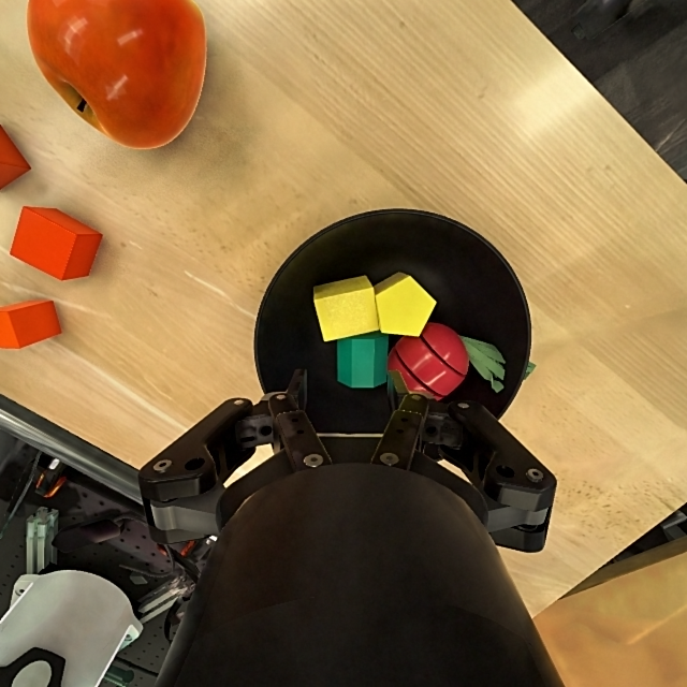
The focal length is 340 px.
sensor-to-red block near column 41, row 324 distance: 26.1 cm
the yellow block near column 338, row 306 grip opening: 3.9 cm
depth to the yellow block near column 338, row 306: 22.5 cm
